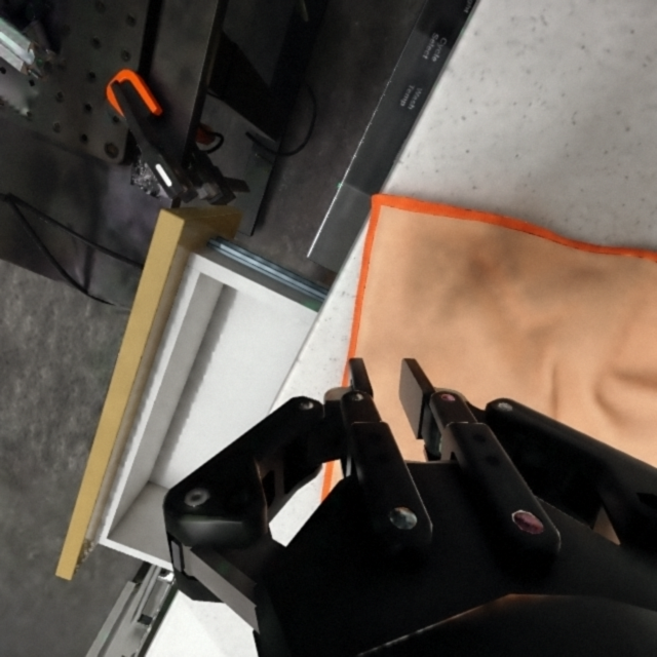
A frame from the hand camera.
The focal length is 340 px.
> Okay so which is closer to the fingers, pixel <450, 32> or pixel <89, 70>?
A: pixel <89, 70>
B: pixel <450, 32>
B: pixel <450, 32>
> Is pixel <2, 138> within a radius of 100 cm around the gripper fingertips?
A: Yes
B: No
A: Yes
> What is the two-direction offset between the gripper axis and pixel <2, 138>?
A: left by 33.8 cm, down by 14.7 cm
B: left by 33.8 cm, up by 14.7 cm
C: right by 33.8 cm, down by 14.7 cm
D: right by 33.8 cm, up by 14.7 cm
B: left by 33.8 cm, up by 14.7 cm
